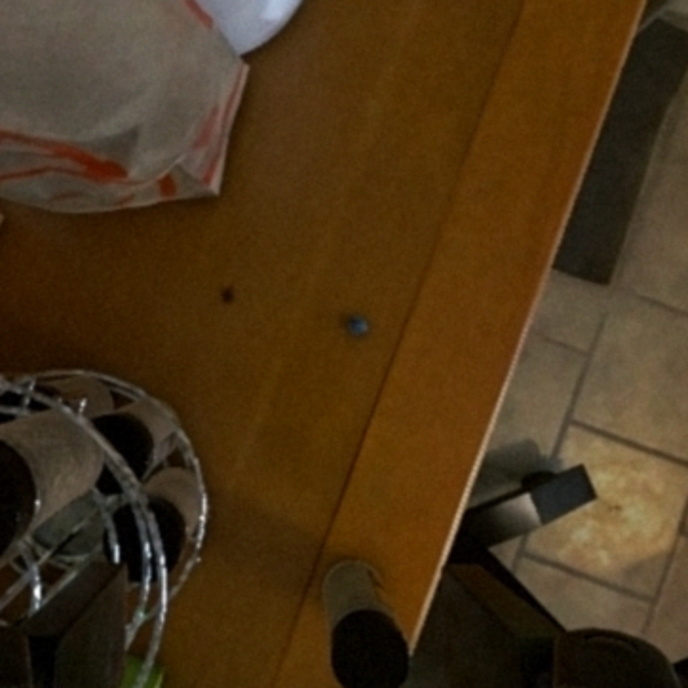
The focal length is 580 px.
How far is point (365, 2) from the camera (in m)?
0.422
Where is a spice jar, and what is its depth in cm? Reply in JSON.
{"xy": [358, 593], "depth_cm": 35.4}
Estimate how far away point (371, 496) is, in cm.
41.0
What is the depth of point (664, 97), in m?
1.287
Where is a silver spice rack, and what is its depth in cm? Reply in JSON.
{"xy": [86, 514], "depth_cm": 40.8}
